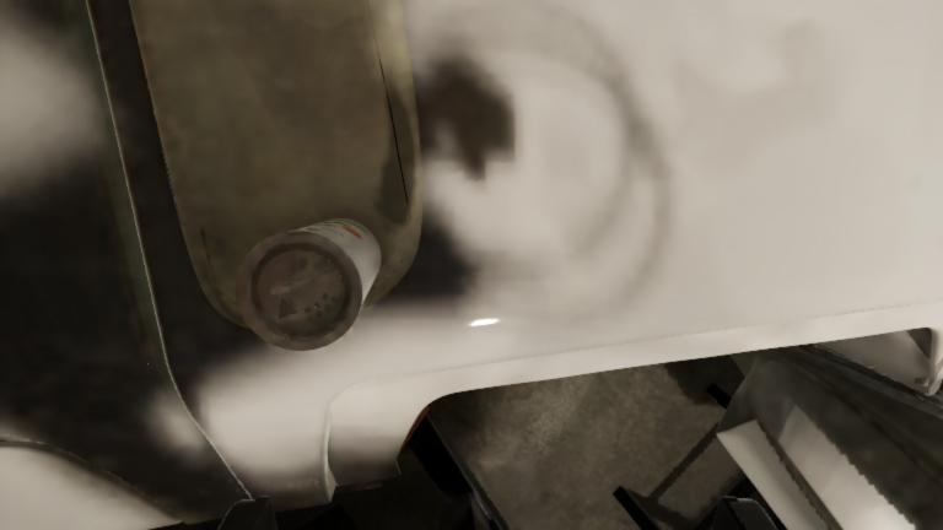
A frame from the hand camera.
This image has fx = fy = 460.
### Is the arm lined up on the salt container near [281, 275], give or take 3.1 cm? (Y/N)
N.

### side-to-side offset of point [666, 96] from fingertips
10.3 cm right.

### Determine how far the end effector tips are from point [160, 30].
Approximately 24.7 cm.

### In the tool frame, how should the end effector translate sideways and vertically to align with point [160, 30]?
15.2 cm left / 10.8 cm up.

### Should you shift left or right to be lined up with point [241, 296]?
Left.

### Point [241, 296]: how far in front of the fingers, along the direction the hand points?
Approximately 6.1 cm.

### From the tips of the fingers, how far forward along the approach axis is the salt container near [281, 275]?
Approximately 6.6 cm.

